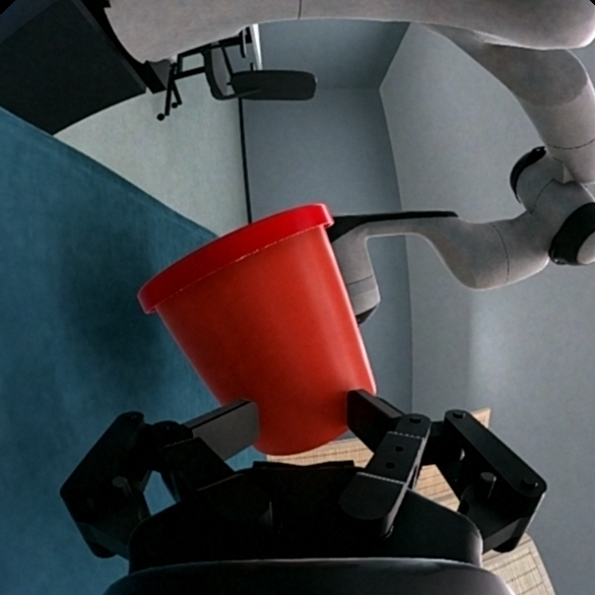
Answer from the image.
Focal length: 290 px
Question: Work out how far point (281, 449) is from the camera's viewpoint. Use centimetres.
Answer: Approximately 14.0 cm.

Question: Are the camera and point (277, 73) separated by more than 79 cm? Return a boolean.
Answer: true

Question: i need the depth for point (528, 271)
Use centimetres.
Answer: I'd say 36.8 cm.

